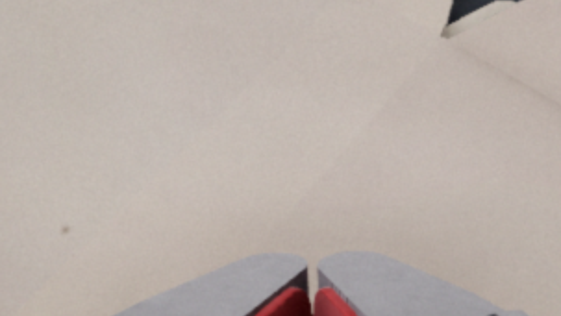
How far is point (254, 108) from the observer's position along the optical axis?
0.305 m

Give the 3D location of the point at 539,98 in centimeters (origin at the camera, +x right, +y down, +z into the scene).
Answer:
(12.2, -2.8, 29.5)

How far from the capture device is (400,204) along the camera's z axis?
275mm

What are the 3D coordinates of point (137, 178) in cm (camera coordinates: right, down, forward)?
(-6.1, 0.9, 29.2)

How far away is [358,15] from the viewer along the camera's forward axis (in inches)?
12.88

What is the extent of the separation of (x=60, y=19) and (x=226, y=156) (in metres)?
0.121

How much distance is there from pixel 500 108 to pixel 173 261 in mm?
161

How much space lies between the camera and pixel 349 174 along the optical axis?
0.933ft

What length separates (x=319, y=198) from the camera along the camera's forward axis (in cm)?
28.0

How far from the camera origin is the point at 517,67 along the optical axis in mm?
301

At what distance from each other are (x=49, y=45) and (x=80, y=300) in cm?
13.4

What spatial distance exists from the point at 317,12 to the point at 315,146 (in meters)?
0.079

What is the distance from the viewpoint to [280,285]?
15.1 cm

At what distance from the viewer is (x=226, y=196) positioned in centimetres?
28.4

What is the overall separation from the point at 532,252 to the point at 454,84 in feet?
0.291

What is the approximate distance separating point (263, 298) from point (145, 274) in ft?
0.447

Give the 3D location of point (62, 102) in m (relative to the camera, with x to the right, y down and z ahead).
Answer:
(-0.100, -0.026, 0.316)

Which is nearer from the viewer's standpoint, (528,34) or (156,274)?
(156,274)

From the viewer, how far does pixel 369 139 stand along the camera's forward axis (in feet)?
0.959
